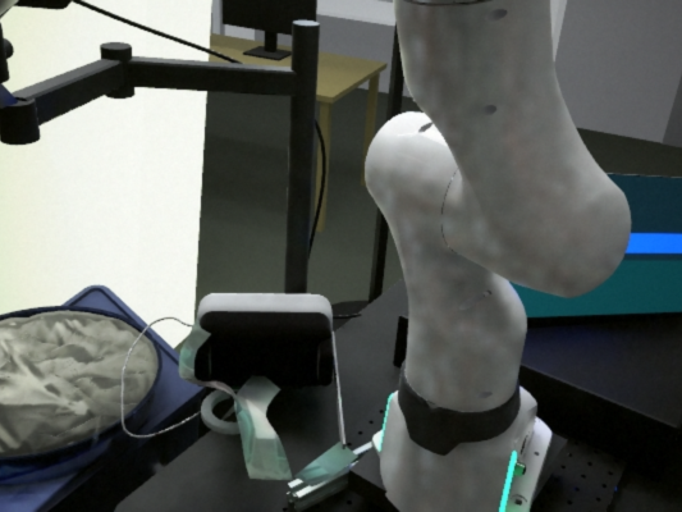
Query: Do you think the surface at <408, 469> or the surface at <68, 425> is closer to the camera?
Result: It's the surface at <408, 469>.
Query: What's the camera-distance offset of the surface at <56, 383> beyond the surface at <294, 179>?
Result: My estimate is 96.5 cm.
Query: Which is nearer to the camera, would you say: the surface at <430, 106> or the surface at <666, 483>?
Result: The surface at <430, 106>.
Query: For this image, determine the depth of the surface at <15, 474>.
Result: 165.9 cm.
